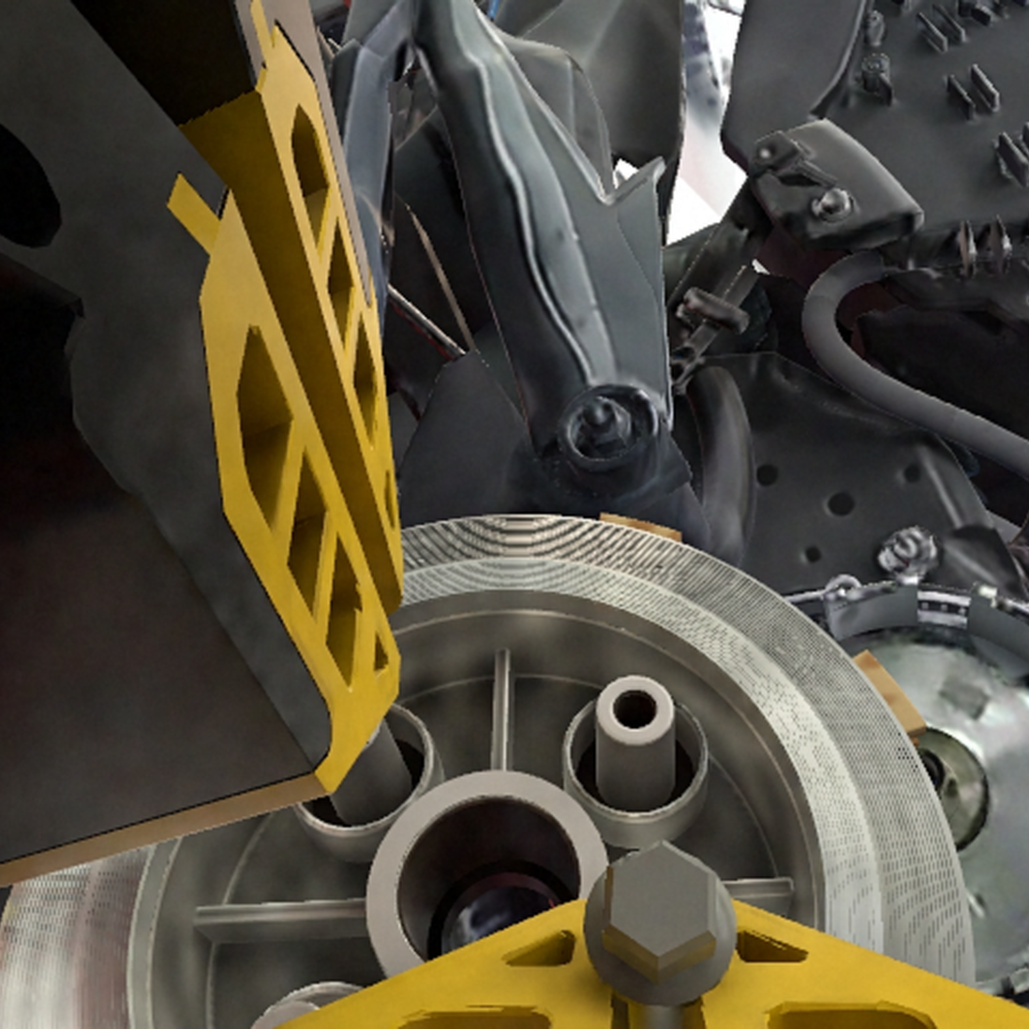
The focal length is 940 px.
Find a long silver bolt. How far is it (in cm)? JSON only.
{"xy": [633, 925], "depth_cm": 6.5}
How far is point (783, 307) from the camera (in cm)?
55.0
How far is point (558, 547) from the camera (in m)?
0.14
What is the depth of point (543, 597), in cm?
13.2
